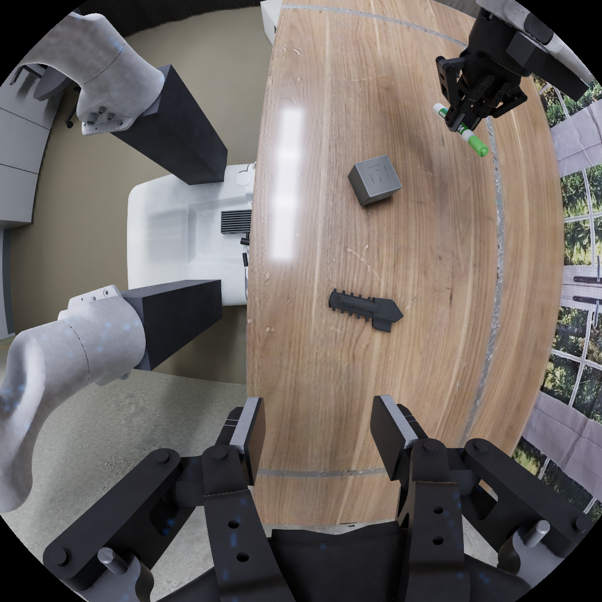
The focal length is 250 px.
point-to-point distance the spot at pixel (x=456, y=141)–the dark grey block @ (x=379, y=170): 22 cm
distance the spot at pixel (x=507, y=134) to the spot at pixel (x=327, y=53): 42 cm
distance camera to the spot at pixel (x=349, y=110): 34 cm
